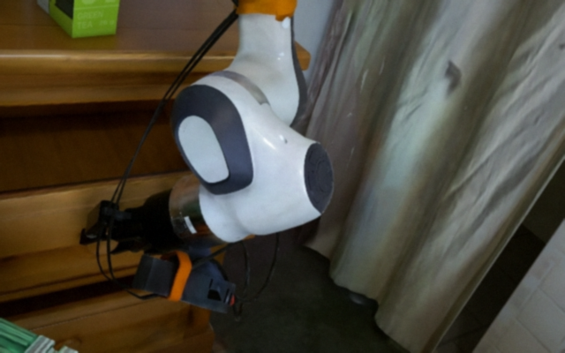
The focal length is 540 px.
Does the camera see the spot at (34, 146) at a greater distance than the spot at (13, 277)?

yes

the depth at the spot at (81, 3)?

73.9 cm

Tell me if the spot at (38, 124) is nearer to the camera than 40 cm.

no

